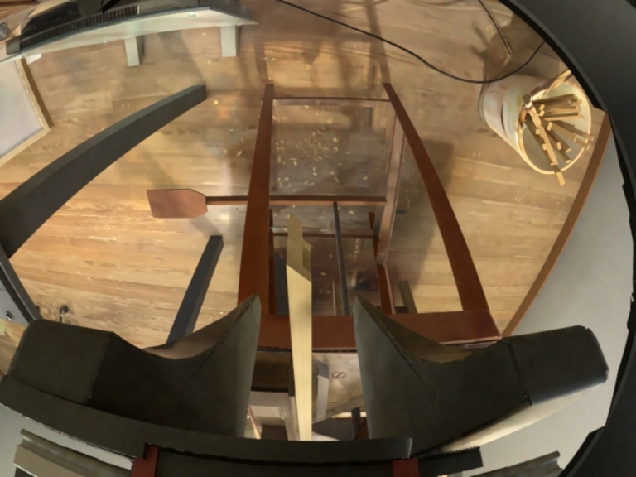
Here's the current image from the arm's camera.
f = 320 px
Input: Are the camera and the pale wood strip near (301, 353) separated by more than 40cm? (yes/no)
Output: no
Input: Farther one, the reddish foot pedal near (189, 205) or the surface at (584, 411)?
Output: surface at (584, 411)
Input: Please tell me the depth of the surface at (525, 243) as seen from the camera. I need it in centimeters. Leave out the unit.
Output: 136
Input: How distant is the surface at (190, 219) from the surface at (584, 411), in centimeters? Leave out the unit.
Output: 201
